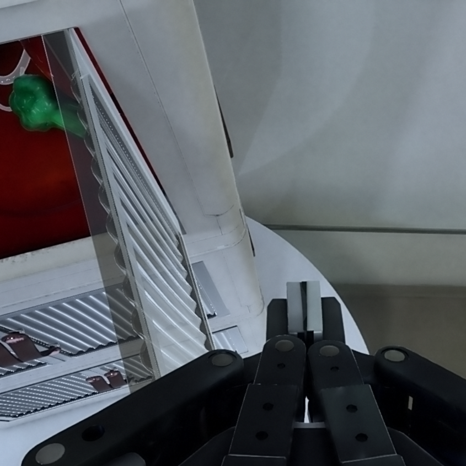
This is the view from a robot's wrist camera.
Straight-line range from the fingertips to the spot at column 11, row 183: 337 millimetres.
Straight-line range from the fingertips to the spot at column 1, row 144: 363 millimetres.
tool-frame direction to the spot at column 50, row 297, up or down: Down.
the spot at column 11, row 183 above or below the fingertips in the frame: Above.
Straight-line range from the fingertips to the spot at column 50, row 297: 300 millimetres.
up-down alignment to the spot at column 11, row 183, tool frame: Down 31 millimetres.
